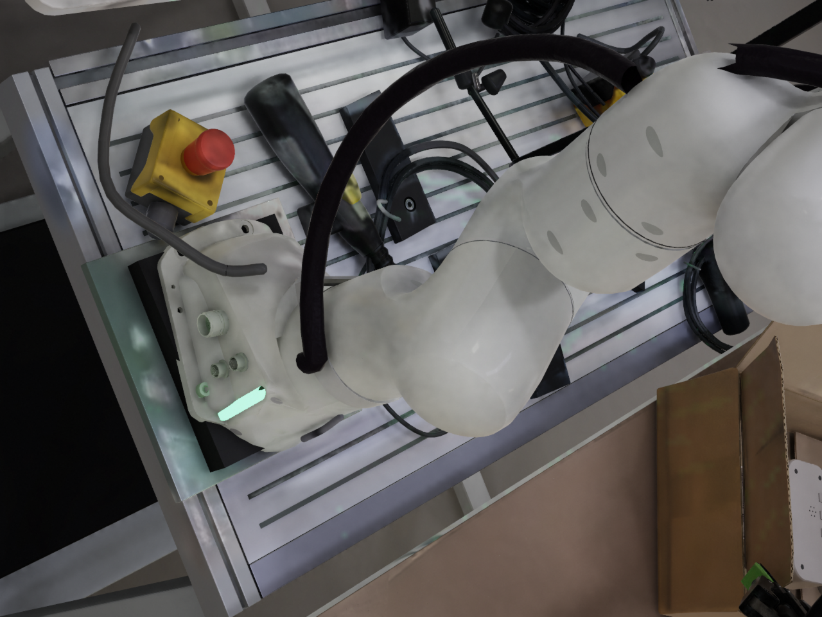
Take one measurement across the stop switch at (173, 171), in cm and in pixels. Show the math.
Physical size ≈ 8.7 cm
Edges: (134, 158), (221, 188)
Size in the image = sqrt((221 - 134)^2 + (188 - 158)^2) = 92 px
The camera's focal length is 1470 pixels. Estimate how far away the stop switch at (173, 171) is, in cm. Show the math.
Depth = focal length * physical size / size in the image = 1470 * 8.7 / 92 = 139.0 cm
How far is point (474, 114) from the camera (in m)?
1.714
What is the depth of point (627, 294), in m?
1.822
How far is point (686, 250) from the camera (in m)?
0.991
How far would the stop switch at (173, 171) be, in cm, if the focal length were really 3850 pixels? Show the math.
Depth = focal length * physical size / size in the image = 3850 * 8.7 / 92 = 364.1 cm
